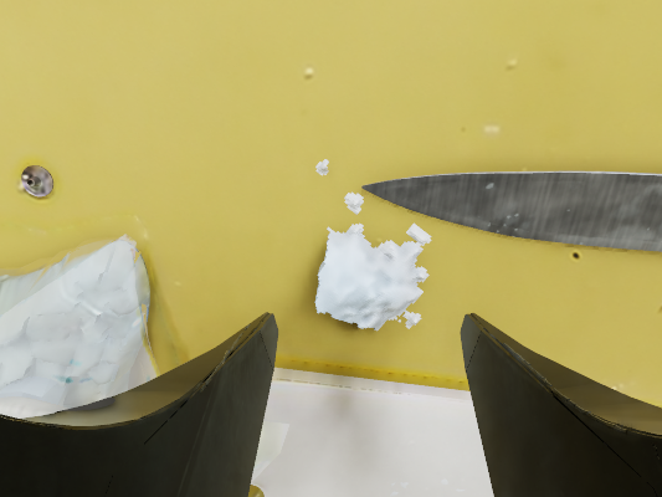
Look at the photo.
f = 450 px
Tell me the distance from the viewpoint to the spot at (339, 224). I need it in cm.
17.9 cm
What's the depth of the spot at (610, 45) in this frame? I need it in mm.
153 mm
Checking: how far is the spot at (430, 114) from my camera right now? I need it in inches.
6.5 in
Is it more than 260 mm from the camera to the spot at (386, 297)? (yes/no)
No
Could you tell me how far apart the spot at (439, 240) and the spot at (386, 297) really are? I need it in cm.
3.1 cm
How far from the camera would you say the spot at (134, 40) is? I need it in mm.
164 mm
